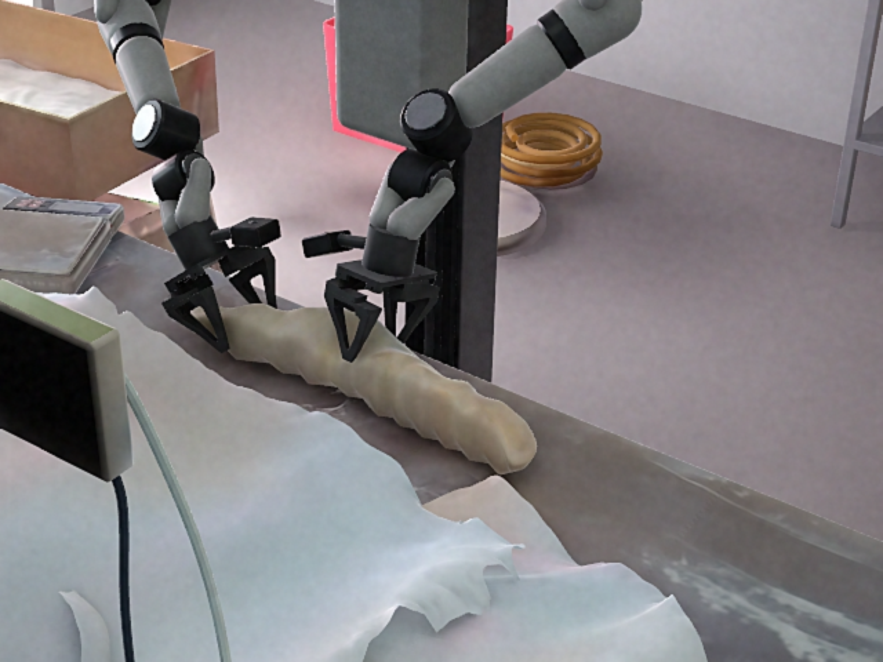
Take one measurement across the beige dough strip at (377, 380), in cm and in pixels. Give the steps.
Real size ≈ 8.1 cm
Endpoints: (367, 404), (396, 337)
Size in pixels = √((396 − 367)² + (404 − 337)²) = 73 px
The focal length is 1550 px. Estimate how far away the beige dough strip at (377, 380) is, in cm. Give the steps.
Depth = focal length × real size / size in pixels = 1550 × 8.1 / 73 = 172.0 cm
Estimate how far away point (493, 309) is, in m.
2.39
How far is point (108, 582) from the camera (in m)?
1.31
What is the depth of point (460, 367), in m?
2.37
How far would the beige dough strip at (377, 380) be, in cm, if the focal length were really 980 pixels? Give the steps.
Depth = focal length × real size / size in pixels = 980 × 8.1 / 73 = 108.7 cm
